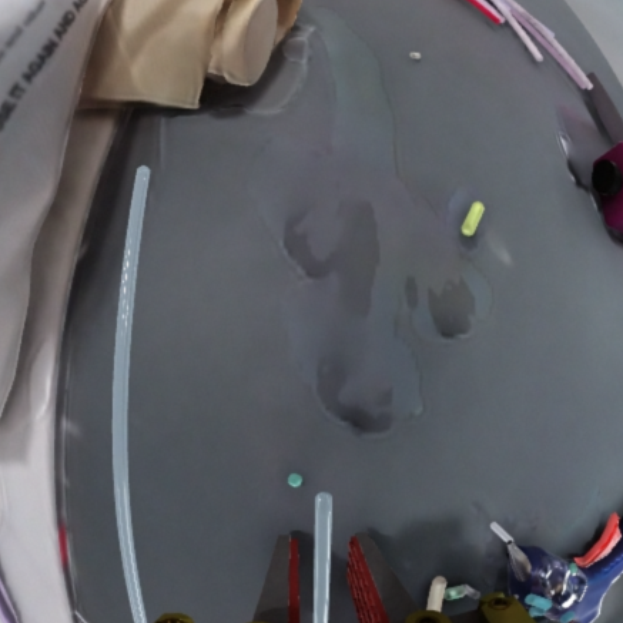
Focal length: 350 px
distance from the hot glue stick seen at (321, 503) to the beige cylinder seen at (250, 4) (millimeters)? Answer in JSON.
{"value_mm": 213}
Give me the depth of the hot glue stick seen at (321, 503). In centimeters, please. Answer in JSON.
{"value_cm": 12.2}
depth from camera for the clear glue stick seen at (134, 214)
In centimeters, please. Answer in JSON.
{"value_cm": 13.9}
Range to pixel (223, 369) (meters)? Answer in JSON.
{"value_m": 0.137}
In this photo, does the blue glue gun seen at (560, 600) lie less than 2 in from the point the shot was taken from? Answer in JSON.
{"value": false}
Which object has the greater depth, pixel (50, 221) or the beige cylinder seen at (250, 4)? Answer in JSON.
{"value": "pixel (50, 221)"}
